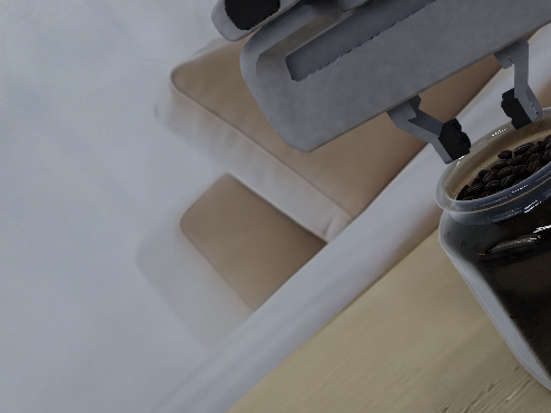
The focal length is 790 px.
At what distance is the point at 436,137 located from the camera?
0.43 meters

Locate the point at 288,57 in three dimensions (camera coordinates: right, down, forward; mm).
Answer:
(7, -81, 423)

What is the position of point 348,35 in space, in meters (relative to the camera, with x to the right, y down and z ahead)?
(0.039, -0.090, 0.406)

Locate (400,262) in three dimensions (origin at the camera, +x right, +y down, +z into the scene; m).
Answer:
(0.117, 0.052, 0.734)

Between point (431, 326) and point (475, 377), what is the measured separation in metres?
0.09

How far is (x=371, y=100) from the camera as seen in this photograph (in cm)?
41.8

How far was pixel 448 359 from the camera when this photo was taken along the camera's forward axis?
564 millimetres

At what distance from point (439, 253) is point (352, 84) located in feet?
1.06

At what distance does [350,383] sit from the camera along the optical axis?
61.7 centimetres

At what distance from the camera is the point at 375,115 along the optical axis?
16.66 inches

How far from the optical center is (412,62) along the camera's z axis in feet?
1.31

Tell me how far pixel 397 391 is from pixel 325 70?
0.862ft

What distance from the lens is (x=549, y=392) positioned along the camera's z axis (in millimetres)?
473

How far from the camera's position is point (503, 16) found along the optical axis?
0.37m

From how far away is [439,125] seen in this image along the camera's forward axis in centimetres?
43.7

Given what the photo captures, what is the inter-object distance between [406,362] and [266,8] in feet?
1.02
